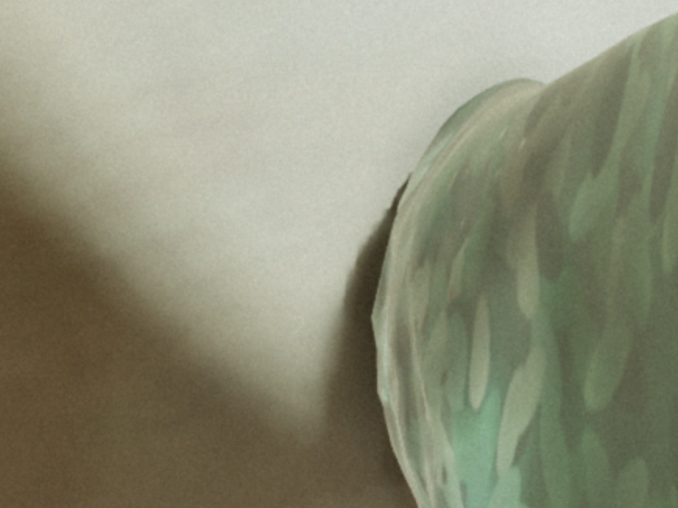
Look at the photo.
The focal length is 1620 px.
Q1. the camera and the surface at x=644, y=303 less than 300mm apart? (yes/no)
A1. yes

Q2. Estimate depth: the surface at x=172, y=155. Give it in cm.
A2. 36.7cm

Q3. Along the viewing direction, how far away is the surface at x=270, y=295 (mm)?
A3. 372mm

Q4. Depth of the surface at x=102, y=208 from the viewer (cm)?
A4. 36.9cm

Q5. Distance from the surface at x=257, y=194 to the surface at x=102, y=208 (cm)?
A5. 3.6cm

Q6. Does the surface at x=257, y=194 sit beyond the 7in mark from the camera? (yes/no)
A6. yes

